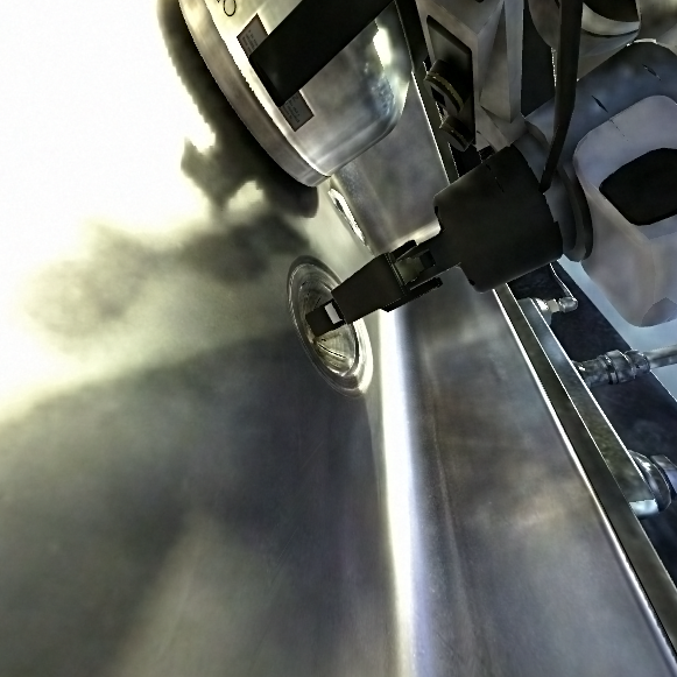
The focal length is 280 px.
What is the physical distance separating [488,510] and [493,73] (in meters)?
0.254

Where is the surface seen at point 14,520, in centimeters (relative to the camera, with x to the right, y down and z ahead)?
(-7.5, 4.2, 6.7)

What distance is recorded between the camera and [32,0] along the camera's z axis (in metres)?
0.116

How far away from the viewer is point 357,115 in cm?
21.5

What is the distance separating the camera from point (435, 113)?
1.128 feet

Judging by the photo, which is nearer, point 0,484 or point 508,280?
point 0,484

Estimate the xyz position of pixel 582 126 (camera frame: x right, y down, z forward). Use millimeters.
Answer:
(109, -94, 125)

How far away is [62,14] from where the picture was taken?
126mm

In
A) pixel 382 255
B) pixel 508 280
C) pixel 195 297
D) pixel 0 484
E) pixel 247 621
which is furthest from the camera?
pixel 508 280

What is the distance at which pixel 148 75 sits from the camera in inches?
6.18

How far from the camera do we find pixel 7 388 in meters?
0.073

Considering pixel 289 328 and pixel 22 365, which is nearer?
pixel 22 365

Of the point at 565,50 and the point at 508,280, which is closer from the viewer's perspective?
the point at 565,50

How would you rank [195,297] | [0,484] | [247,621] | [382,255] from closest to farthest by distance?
[0,484] < [247,621] < [195,297] < [382,255]

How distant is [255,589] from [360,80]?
288 mm

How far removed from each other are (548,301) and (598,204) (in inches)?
10.24

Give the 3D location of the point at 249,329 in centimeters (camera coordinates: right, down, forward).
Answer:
(-4.8, -0.5, 15.5)

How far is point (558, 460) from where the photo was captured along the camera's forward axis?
0.190 metres

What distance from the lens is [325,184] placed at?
0.354 metres

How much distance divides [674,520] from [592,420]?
11.3cm

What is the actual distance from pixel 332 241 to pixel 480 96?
0.593 ft

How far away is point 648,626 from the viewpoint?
13.0 centimetres

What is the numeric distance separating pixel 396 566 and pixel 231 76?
0.348 m
